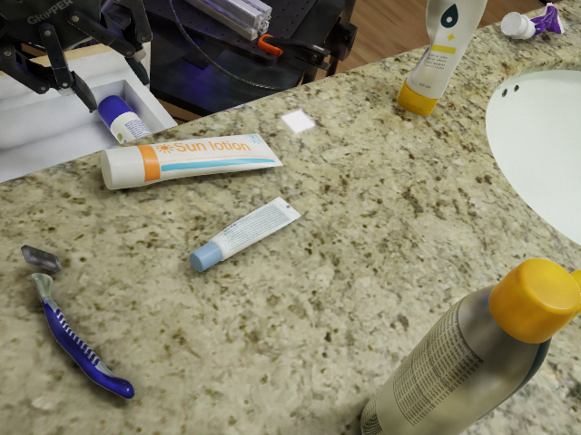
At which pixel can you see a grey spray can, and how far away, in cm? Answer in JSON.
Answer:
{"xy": [420, 390], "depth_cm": 30.4}

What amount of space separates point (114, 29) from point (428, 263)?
1.126 ft

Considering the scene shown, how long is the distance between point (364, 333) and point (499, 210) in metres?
0.218

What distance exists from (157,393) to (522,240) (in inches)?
14.42

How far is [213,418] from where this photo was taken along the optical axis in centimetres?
36.9

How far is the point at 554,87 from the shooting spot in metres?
0.833

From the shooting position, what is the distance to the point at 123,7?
83.2cm

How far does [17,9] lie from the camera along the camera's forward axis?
1.363 feet

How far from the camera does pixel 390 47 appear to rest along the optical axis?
7.486 ft

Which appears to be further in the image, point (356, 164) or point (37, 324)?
point (356, 164)

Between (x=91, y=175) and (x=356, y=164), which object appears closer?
(x=91, y=175)

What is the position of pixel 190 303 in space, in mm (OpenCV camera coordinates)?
(-75, 64, 418)

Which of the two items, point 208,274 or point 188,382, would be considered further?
point 208,274

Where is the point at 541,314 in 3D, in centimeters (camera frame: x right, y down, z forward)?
(10.7, 4.1, 23.7)

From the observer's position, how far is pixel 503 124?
2.594 feet

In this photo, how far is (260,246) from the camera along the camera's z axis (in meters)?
0.465

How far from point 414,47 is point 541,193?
1680 millimetres

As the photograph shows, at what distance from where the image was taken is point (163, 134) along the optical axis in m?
0.523

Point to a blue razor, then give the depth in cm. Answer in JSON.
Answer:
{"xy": [98, 375], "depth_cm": 35.5}
